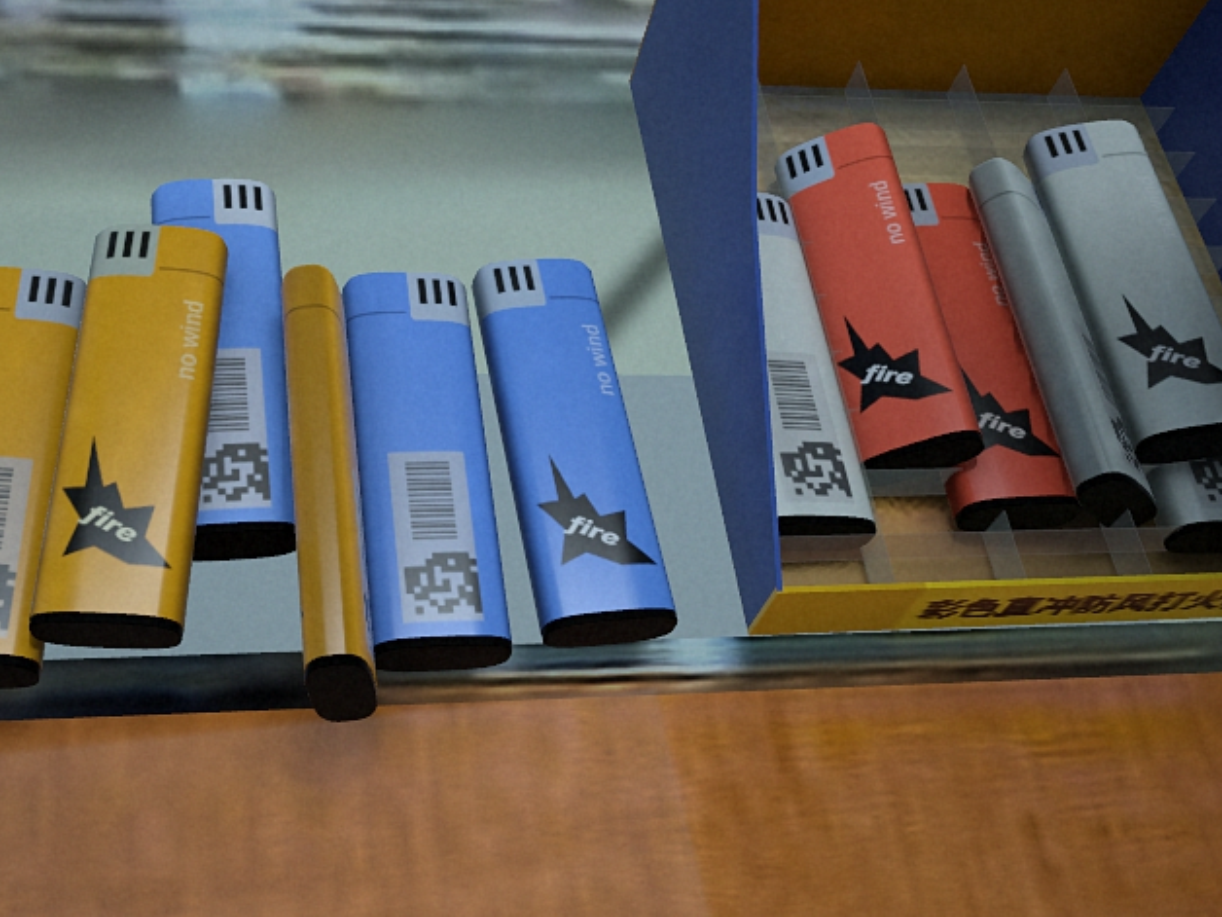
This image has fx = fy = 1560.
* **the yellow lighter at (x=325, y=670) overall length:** 8.4 centimetres
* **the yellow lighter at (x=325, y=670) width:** 1.2 centimetres
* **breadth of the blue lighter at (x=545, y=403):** 2.5 centimetres
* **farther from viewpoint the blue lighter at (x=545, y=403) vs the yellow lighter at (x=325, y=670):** the blue lighter
